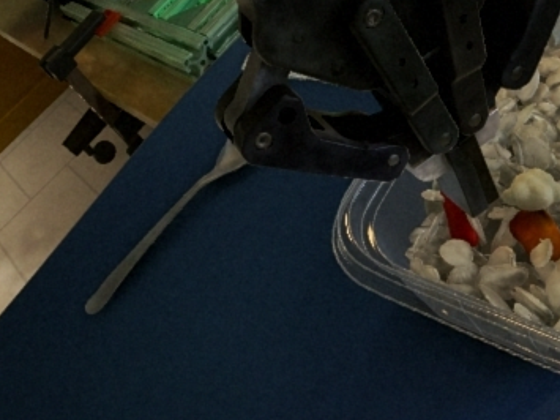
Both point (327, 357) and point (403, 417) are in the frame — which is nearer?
point (403, 417)

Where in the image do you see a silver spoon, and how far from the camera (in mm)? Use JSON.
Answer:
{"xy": [104, 292], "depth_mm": 388}

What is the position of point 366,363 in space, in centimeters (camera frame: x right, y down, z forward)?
(4.0, 7.1, 30.0)

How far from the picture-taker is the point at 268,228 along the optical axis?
36.9 centimetres

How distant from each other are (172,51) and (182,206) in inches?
11.04

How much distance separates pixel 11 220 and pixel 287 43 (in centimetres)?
197.3

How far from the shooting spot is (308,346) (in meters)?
0.316

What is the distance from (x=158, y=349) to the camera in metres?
0.351

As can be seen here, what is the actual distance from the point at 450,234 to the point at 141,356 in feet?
0.603

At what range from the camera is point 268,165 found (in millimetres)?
185

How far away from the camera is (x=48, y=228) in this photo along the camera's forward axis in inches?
73.16

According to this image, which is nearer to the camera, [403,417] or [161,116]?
[403,417]

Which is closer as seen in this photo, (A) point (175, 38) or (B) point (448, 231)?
(B) point (448, 231)

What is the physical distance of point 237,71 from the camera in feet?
1.538

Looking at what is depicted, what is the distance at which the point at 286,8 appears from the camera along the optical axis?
0.163 metres

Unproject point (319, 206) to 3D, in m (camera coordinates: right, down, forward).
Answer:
(0.022, -0.003, 0.363)

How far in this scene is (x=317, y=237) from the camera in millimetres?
351

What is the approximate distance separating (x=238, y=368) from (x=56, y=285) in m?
0.162
